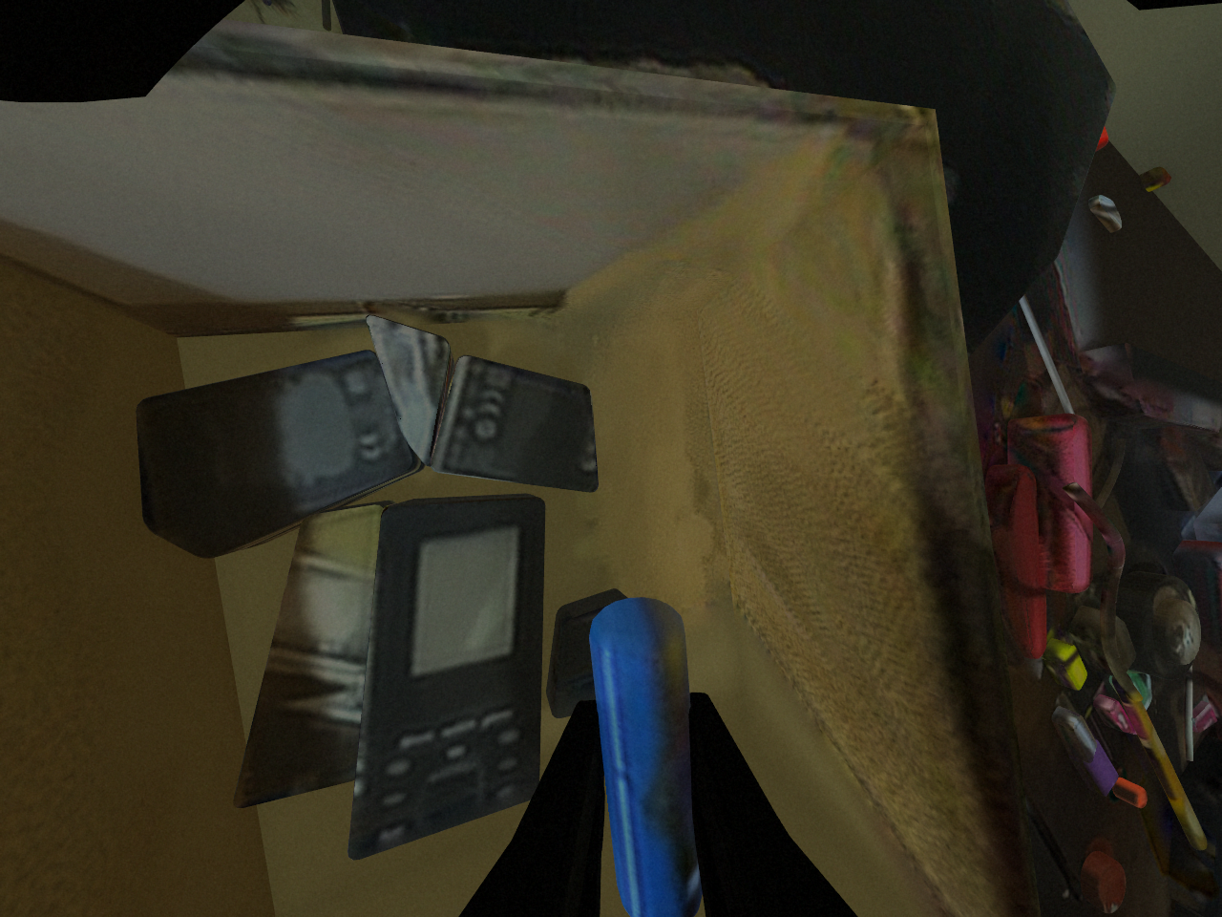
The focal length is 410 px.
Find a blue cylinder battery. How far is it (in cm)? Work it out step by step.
Position in the image: (649, 871)
Edges: (603, 762), (690, 754)
Apparent size = sqrt((690 - 603)^2 + (762 - 754)^2) = 87 px
Physical size ≈ 1.8 cm
Distance = focal length * physical size / apparent size = 410 * 1.8 / 87 = 8.5 cm
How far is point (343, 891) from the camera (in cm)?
14.1
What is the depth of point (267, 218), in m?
0.084
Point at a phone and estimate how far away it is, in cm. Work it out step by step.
Position in the image: (338, 445)
Edges: (256, 373), (290, 528)
Apparent size = sqrt((290 - 256)^2 + (528 - 373)^2) = 159 px
Physical size ≈ 4.5 cm
Distance = focal length * physical size / apparent size = 410 * 4.5 / 159 = 11.6 cm
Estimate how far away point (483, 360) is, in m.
0.123
